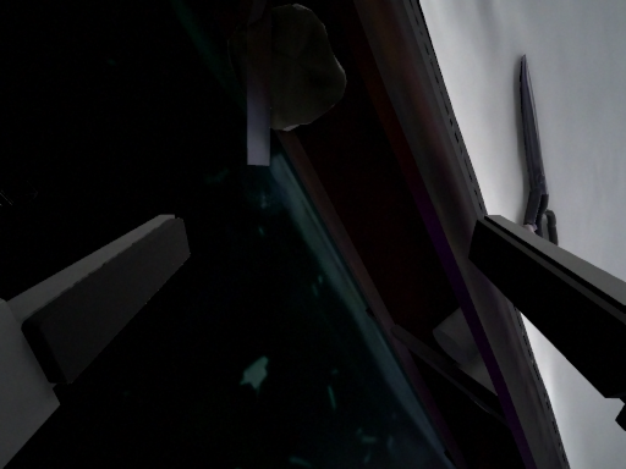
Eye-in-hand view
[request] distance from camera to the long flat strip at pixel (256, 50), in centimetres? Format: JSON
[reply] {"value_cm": 73.4}
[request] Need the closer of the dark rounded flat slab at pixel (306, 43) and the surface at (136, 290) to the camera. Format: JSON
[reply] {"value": "surface at (136, 290)"}
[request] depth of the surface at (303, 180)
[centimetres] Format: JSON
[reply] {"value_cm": 98.4}
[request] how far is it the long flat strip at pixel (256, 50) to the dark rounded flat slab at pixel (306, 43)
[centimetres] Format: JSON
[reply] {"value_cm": 14.8}
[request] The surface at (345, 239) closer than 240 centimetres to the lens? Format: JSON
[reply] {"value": true}
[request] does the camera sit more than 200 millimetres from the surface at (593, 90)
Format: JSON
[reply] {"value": true}
